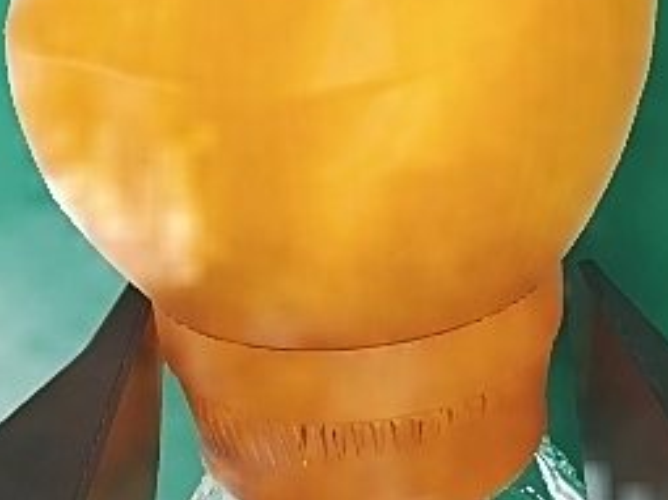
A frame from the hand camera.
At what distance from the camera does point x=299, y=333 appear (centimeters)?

Roughly 15.2 cm.

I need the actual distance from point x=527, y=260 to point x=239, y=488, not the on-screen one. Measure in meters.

Roughly 0.052 m.

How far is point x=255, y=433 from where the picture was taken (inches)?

Roughly 6.6 in.

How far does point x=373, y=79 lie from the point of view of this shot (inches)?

Roughly 5.0 in.

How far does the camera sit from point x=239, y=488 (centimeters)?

Roughly 17.7 cm.

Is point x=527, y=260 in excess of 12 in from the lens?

No.

